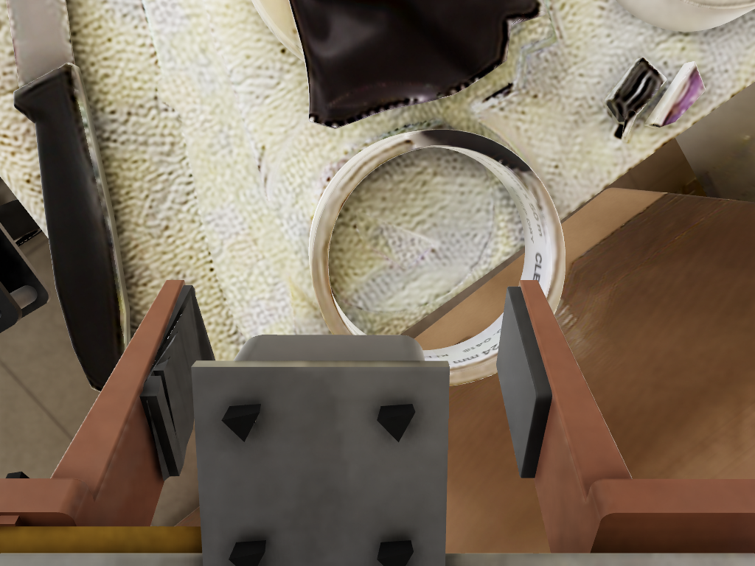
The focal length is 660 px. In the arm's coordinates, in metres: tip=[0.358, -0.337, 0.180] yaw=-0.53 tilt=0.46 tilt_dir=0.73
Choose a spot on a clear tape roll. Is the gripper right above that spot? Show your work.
Clear tape roll: pixel (532, 197)
Where the gripper would land: (325, 266)
Error right in the picture: about 0.073 m
Error up in the picture: about 0.026 m
Picture right, in the arm's axes = (cos(yaw), sin(yaw)) = (cos(-0.53), sin(-0.53)) = (0.863, -0.506)
Picture up, in the arm's axes = (-sin(yaw), cos(yaw)) = (0.506, 0.863)
Move = error right * picture right + error up * picture up = 0.073 * (0.863, -0.506) + 0.026 * (0.506, 0.863) = (0.076, -0.014) m
Target = tip + move = (0.358, -0.337) + (0.076, -0.014) = (0.434, -0.351) m
Length of the move = sqrt(0.076^2 + (-0.014)^2) = 0.077 m
Lined up (within 0.02 m)? 0.077 >= 0.02, so no
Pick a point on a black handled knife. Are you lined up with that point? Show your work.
Black handled knife: pixel (71, 252)
Where the gripper would land: (325, 266)
Error right in the picture: about -0.089 m
Error up in the picture: about 0.007 m
Picture right, in the arm's axes = (cos(yaw), sin(yaw)) = (cos(-0.53), sin(-0.53)) = (0.863, -0.506)
Picture up, in the arm's axes = (-sin(yaw), cos(yaw)) = (0.506, 0.863)
Move = error right * picture right + error up * picture up = -0.089 * (0.863, -0.506) + 0.007 * (0.506, 0.863) = (-0.073, 0.051) m
Target = tip + move = (0.358, -0.337) + (-0.073, 0.051) = (0.285, -0.286) m
Length of the move = sqrt((-0.073)^2 + 0.051^2) = 0.089 m
Lined up (within 0.02 m)? 0.089 >= 0.02, so no
